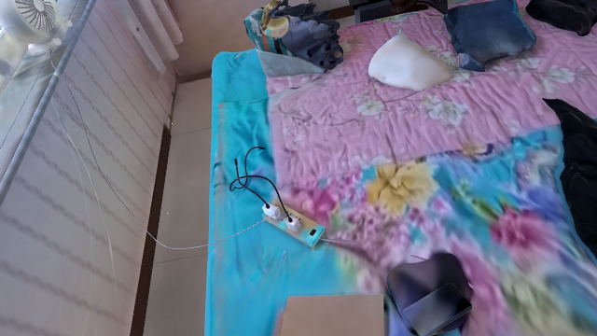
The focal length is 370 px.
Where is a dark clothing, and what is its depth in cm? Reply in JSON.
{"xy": [320, 39], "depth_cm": 136.1}
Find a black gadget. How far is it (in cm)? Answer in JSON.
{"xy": [443, 299], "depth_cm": 82.2}
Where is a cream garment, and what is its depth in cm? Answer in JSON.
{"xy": [418, 73], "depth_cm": 127.0}
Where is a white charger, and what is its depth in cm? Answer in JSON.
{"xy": [291, 224], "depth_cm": 98.2}
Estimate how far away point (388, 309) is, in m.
0.86
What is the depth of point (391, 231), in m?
0.98
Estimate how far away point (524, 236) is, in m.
0.90
